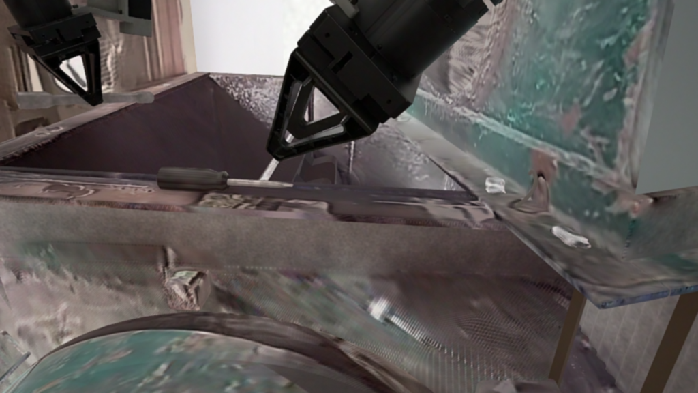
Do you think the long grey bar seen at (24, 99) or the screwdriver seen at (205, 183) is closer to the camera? That's the screwdriver.
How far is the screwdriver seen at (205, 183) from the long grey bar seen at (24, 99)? Close to 27.4 centimetres.
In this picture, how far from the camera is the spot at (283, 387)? Somewhere near 28.6 centimetres.
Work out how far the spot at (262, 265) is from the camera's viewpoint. About 40.4 centimetres from the camera.
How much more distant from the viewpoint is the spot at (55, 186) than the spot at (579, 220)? 6.5 centimetres, approximately.
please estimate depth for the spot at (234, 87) 95.4 centimetres.
